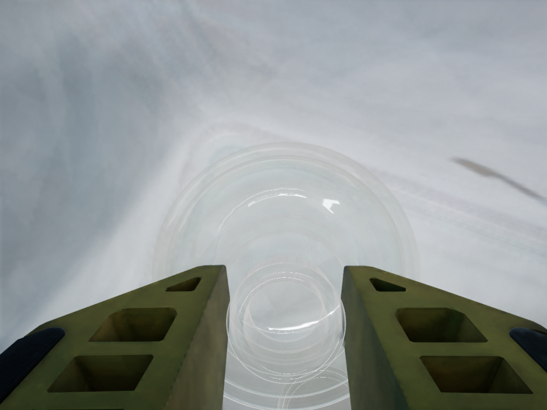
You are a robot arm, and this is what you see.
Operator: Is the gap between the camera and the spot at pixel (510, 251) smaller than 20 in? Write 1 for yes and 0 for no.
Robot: 1
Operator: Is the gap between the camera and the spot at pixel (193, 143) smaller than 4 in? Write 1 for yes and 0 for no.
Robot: 0
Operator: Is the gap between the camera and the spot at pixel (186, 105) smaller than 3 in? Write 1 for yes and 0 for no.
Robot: 0
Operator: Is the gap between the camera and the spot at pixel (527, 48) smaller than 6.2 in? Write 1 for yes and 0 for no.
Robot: 1
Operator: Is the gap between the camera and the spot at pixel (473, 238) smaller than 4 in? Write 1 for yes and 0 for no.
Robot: 0
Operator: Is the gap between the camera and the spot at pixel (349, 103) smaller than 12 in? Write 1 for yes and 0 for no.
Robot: 1
